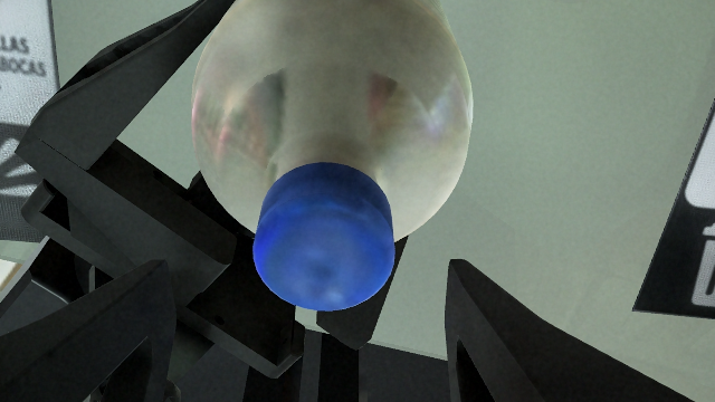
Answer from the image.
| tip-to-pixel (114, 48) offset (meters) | 0.073 to the left, 0.001 up, 0.129 forward |
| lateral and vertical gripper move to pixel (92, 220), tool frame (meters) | 0.072 to the left, 0.037 down |
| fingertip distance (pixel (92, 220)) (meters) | 0.115 |
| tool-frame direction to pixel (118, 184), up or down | down |
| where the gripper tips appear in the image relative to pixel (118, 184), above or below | below |
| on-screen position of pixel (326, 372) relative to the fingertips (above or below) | below |
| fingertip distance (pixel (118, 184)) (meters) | 0.107 |
